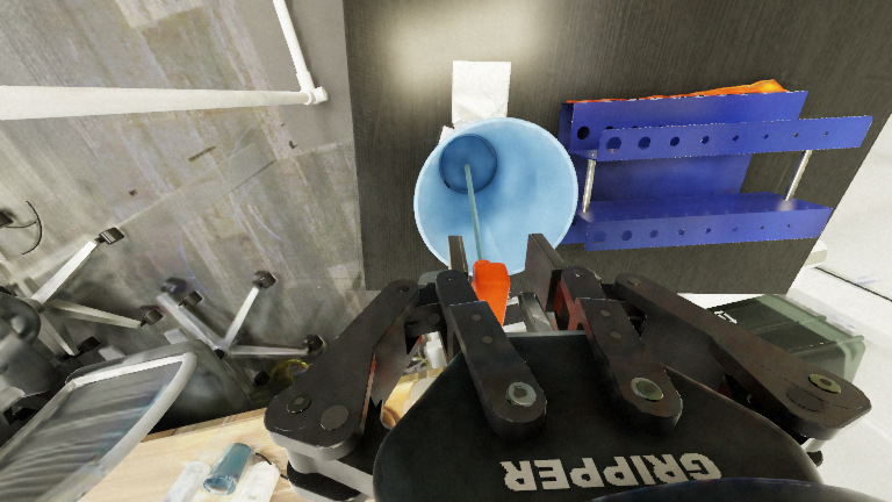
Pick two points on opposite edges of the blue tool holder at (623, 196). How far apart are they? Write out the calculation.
Real size ≈ 12.6 cm
Opposite edges: (710, 90), (719, 242)
Size in the image = √((719 - 710)² + (242 - 90)²) = 152 px
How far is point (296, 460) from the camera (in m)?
0.070
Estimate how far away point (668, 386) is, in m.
0.064
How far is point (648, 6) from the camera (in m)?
0.248
